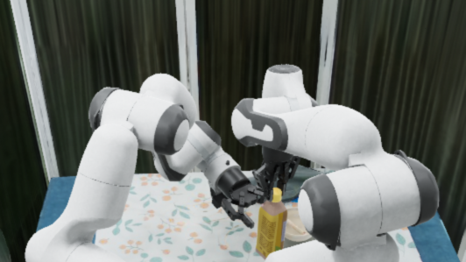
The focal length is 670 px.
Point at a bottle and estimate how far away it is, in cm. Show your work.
Location: (277, 211)
Edge pixels: (257, 228), (285, 231)
Span in the image = sqrt((285 - 257)^2 + (231 - 228)^2) = 28 px
Real span: about 7.0 cm
Depth = focal length * real span / span in the image = 670 * 7.0 / 28 = 167.5 cm
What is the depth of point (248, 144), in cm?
138.4
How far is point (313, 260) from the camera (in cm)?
122.3
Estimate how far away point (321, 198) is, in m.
1.009
